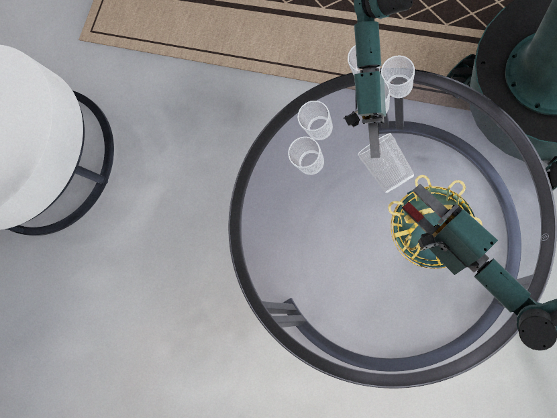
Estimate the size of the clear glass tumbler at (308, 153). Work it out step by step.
True span ≈ 8.1 cm
Edge pixels: (295, 167), (318, 144)
Span in pixels = √((318 − 295)² + (167 − 144)²) = 33 px
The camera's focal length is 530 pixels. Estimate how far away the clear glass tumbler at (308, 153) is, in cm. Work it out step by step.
Distance = focal length × true span ÷ span in pixels = 530 × 8.1 ÷ 33 = 130.1 cm
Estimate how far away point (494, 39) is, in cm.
151.0
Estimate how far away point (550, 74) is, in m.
1.304
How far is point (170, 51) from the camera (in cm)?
206.5
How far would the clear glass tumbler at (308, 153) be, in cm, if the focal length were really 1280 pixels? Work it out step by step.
Distance = focal length × true span ÷ span in pixels = 1280 × 8.1 ÷ 33 = 314.2 cm
